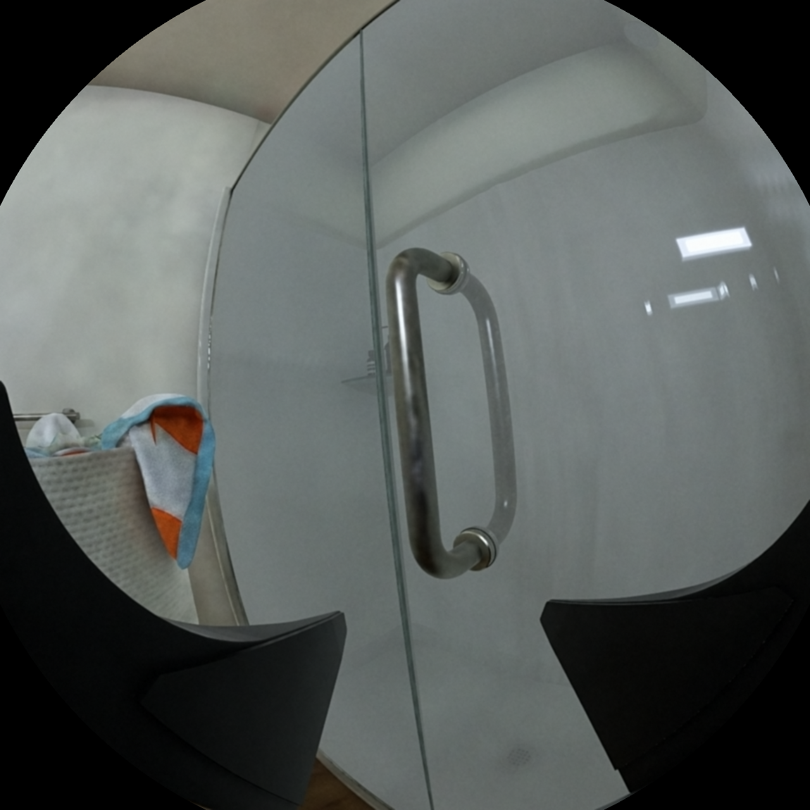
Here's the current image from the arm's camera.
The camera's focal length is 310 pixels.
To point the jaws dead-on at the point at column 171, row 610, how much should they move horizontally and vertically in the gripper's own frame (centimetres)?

left by 32.6 centimeters, then down by 22.6 centimeters

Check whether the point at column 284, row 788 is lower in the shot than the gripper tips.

yep

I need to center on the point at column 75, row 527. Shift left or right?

left

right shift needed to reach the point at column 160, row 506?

nope

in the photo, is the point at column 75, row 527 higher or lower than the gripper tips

higher

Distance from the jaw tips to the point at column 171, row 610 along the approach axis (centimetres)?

~13.4 centimeters

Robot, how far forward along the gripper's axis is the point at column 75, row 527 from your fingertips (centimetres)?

~6.9 centimeters

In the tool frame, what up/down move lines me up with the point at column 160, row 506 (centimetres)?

down by 7.4 centimeters

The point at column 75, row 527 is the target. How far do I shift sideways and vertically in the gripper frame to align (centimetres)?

left by 35.4 centimeters, then down by 6.3 centimeters

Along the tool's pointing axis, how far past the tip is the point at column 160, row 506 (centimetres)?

~16.7 centimeters

